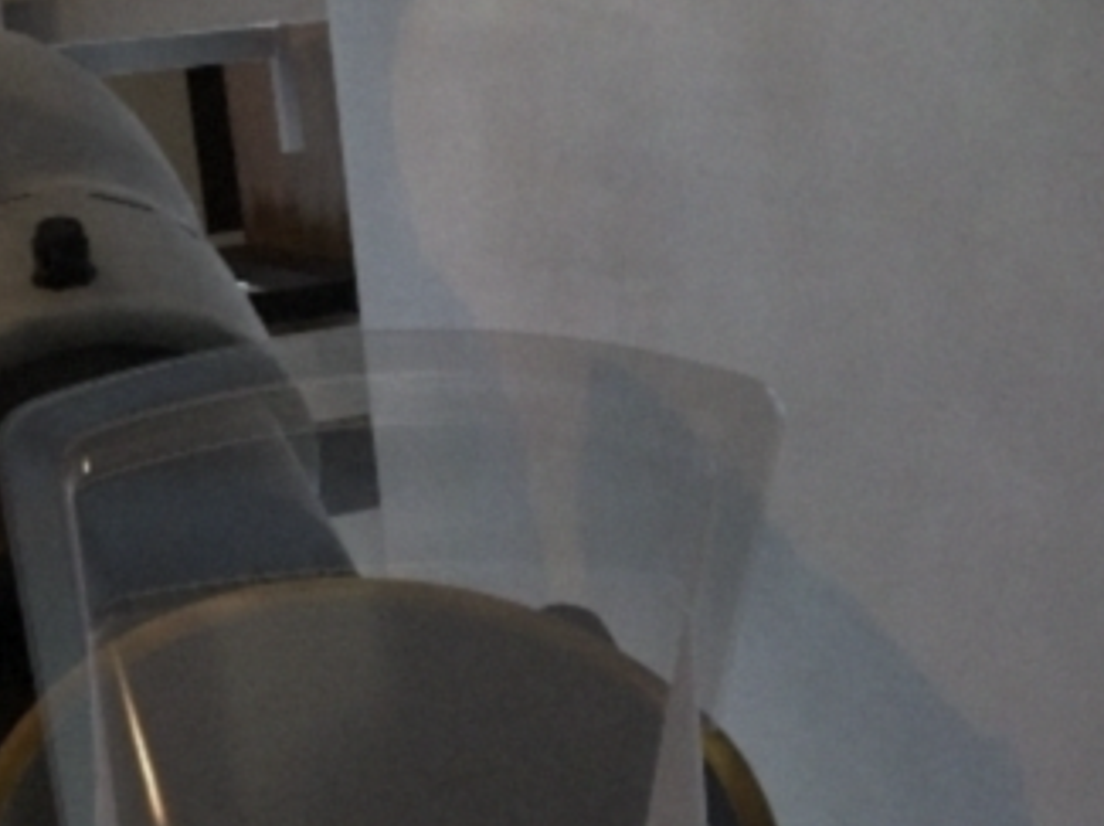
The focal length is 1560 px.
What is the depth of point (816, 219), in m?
0.332
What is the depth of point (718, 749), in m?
0.138
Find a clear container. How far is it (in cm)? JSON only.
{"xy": [419, 688], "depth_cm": 11.6}
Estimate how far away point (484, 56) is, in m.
0.493
